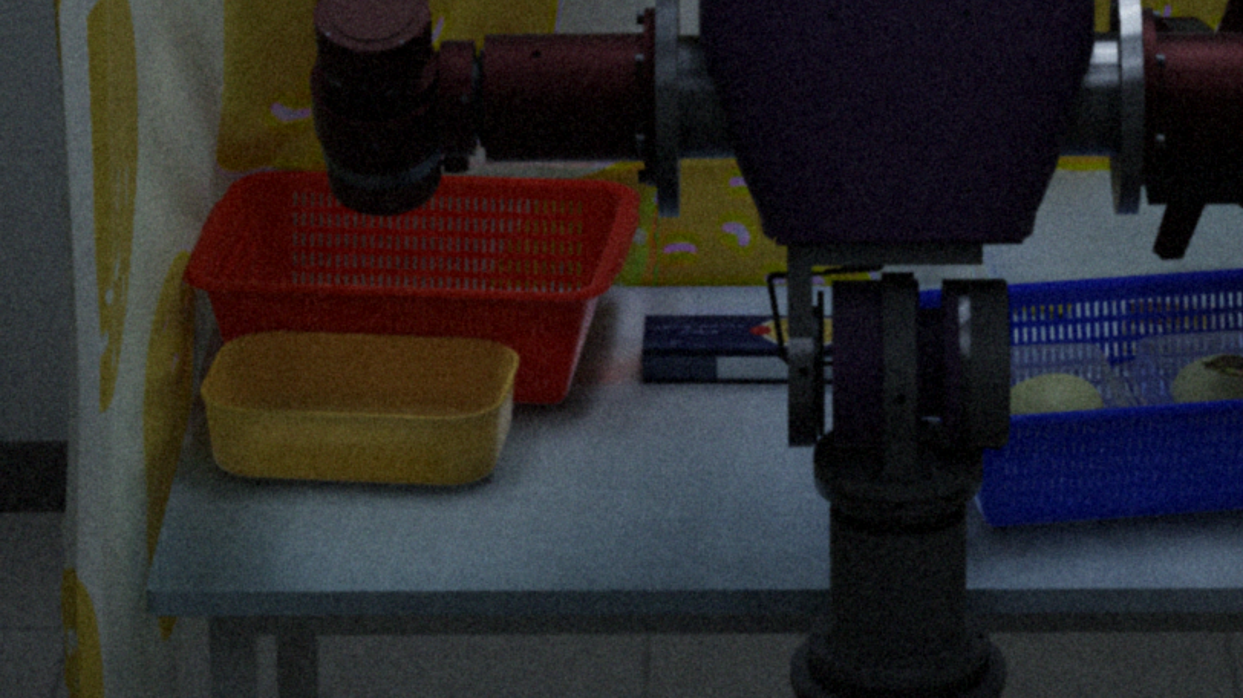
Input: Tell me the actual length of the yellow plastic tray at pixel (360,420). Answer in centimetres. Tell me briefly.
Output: About 24 centimeters.
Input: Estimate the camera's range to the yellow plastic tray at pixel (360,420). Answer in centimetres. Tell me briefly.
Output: Close to 456 centimeters.
